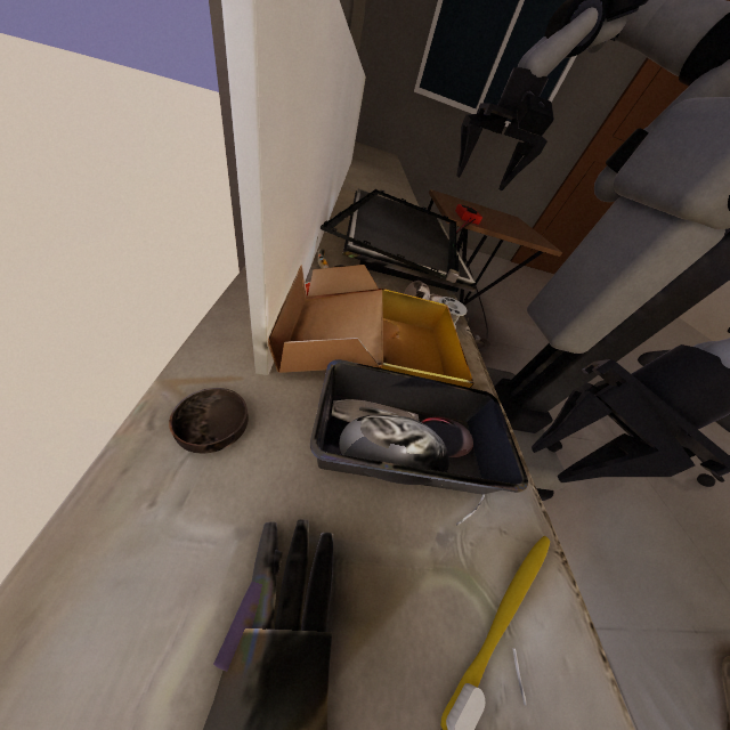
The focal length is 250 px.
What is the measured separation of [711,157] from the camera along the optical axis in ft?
1.158

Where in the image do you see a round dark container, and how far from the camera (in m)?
(203, 421), 0.251 m

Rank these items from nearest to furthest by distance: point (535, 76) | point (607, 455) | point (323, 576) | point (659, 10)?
1. point (323, 576)
2. point (607, 455)
3. point (535, 76)
4. point (659, 10)

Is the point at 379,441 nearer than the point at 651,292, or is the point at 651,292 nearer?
the point at 379,441

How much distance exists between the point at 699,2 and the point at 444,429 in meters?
0.825

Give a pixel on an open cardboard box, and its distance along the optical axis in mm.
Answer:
[313, 319], 379 mm

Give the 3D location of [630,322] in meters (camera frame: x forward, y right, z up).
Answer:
(0.561, 0.586, 0.095)

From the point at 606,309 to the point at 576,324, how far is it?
0.170 feet

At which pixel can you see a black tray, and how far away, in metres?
[505,467], 0.260 metres

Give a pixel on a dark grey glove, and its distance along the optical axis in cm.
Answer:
(290, 683), 14.5 cm

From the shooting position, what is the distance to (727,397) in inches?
7.20

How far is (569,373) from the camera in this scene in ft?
2.243

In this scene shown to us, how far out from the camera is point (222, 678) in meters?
0.146

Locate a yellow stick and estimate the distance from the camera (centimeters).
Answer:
(463, 702), 16.3 centimeters

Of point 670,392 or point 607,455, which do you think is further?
point 607,455

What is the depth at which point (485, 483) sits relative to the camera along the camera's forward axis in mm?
226

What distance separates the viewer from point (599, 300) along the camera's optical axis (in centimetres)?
49.9

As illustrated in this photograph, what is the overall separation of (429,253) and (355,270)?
0.924ft

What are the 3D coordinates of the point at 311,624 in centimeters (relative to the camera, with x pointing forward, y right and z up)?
(16.8, -3.5, -17.1)

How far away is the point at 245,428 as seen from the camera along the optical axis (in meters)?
0.259

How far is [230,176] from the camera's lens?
1.790ft

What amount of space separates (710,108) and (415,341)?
0.531m

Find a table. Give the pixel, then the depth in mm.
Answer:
(511,230), 1180 mm
